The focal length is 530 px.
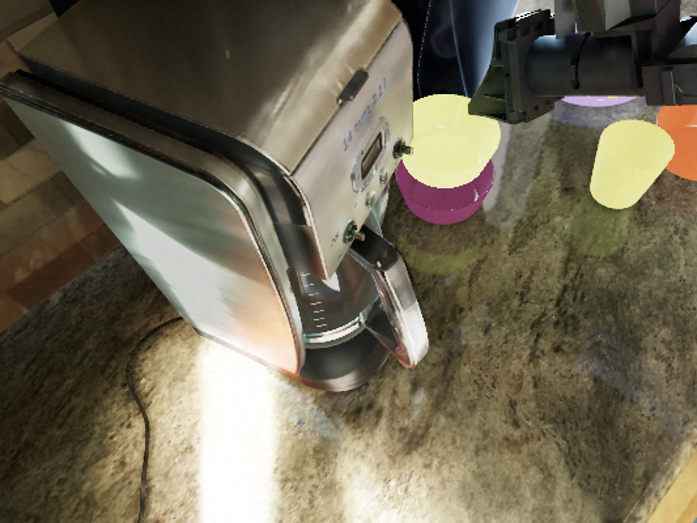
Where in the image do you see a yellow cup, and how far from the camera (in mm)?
(644,160), 633 mm

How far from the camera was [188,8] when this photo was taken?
334 millimetres

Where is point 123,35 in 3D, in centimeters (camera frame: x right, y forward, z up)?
(-13.8, 32.2, 13.8)

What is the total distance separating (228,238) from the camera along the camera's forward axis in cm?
34.0

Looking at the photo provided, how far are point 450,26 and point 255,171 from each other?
0.511m

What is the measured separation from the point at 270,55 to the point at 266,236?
0.355 ft

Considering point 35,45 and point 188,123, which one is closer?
point 188,123

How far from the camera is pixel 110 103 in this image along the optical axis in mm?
314

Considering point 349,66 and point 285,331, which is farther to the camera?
point 285,331

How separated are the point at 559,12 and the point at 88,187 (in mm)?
432

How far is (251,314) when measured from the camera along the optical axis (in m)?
0.447

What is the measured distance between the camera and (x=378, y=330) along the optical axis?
1.666ft

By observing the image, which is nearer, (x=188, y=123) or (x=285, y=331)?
(x=188, y=123)

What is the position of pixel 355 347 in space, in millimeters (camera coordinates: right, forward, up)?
(7, 555, -90)

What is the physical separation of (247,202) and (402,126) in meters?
0.158

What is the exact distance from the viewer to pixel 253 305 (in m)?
0.426

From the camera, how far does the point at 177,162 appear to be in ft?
0.959

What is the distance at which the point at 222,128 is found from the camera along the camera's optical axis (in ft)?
0.927
